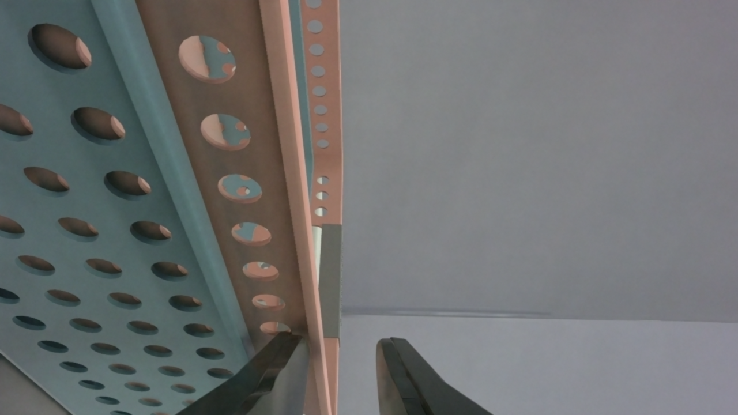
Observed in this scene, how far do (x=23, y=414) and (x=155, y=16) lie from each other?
17.1cm

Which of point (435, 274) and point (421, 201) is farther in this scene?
point (435, 274)

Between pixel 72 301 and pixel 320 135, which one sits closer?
pixel 72 301

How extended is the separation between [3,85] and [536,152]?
22.48 inches

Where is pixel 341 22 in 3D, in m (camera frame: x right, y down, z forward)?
(-0.027, -0.178, 0.482)

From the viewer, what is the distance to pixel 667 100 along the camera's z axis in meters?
0.541

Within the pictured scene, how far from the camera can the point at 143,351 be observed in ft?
0.506

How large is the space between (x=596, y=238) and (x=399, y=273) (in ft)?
0.913

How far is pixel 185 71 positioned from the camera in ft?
0.266

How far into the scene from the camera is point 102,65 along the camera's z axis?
7.8cm

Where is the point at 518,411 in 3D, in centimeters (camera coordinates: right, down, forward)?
(21.1, 28.7, 70.8)

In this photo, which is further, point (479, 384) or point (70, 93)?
point (479, 384)

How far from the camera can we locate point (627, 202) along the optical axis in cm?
64.5

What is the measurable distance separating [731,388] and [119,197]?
35.73 inches

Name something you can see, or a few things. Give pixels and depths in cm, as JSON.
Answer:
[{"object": "blue container", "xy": [31, 314], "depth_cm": 13.9}]

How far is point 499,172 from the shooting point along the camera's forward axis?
61.1cm

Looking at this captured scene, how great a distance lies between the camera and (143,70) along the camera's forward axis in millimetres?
73

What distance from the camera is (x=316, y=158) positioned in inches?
14.37
